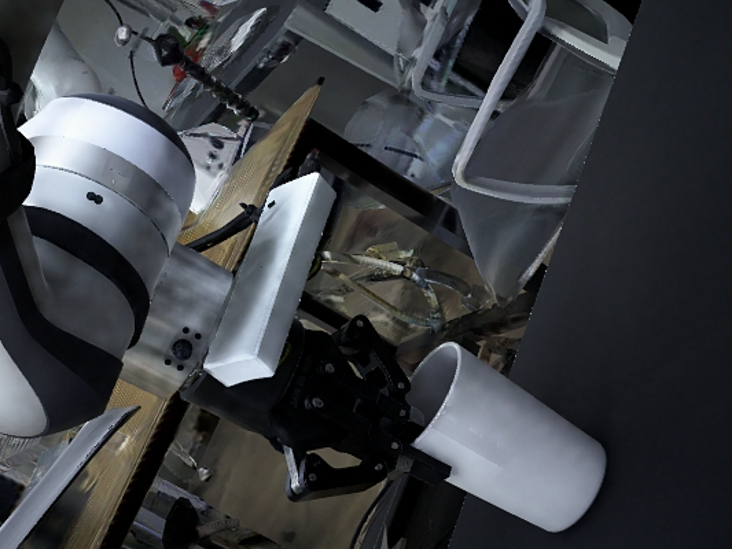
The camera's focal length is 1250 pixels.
> How far is the white mug located at (467, 424) away from pixel (639, 518), in m?
Around 0.118 metres
> The white mug located at (467, 424) is how far from the camera, in m?
Around 0.784 metres
> How far away does pixel (26, 3) sit from the point where this was shot, in m?
Around 0.457 metres
> what depth is pixel (268, 387) at
Give it in m.
Around 0.730 metres
> At what distance from the camera does pixel (664, 435) appear, in m?
Around 0.789 metres
> What distance separates pixel (262, 225) from the camera, in m?
Around 0.723 metres
